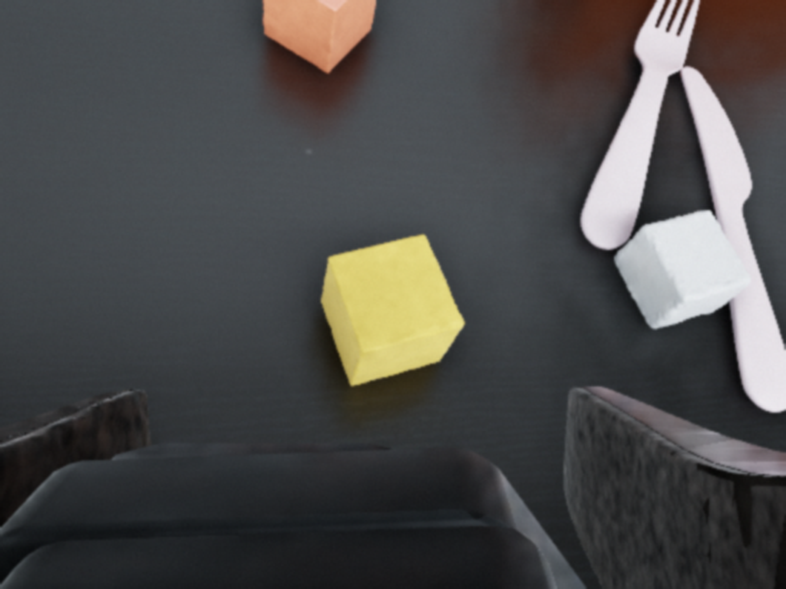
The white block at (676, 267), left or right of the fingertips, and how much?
0.112 metres right

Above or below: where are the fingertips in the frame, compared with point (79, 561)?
above

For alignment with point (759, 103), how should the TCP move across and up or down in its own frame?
0.188 metres right / 0.071 metres up

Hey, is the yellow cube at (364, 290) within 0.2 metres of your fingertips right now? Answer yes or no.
yes

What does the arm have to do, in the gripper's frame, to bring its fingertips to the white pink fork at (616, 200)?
0.101 metres right / 0.029 metres up / 0.171 metres forward

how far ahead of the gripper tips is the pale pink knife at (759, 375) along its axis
0.130 metres

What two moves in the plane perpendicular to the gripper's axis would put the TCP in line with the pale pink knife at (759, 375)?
0.147 metres right / 0.035 metres down

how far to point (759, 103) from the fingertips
0.308 metres

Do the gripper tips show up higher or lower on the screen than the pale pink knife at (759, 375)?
lower

